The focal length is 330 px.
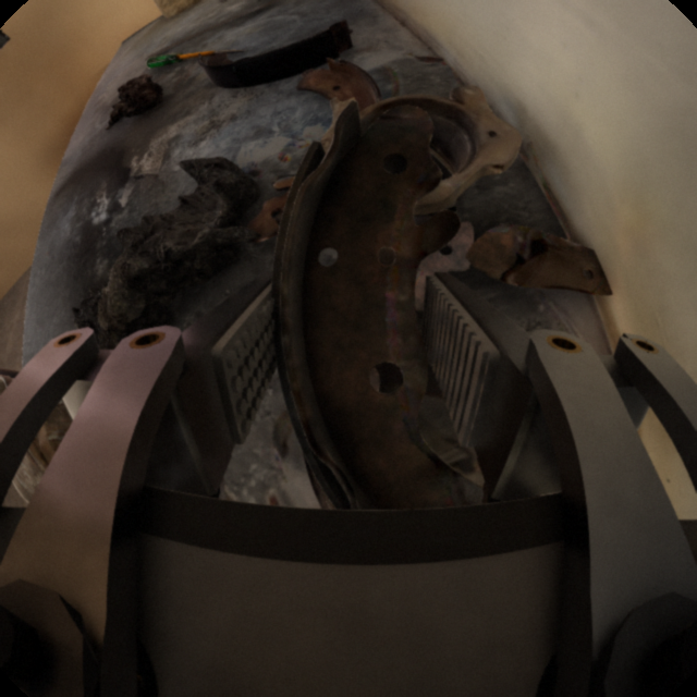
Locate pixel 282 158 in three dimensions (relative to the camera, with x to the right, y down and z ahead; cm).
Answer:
(-5.5, -15.8, 23.7)

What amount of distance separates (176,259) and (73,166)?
0.447 metres

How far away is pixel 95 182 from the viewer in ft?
1.004

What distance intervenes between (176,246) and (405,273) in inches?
6.40

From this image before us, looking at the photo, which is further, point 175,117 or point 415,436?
point 175,117

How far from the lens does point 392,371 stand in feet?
0.626

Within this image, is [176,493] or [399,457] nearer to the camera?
[176,493]

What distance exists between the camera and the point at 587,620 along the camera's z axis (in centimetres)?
1.0

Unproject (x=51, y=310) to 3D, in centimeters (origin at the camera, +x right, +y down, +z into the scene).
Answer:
(-36.1, -4.6, 27.9)

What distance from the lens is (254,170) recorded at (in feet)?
0.788

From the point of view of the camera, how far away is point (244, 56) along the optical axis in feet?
0.963

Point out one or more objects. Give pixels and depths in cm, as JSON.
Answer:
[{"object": "green screwdriver", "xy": [153, 62], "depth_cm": 33.1}, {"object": "brake shoe", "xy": [355, 449], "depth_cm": 9.8}]

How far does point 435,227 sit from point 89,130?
66.9 cm

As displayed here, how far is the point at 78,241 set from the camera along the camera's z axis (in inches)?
11.30

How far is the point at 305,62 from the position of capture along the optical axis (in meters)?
0.247

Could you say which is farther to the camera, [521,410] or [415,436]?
[415,436]

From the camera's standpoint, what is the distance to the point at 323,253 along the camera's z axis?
21.3 centimetres
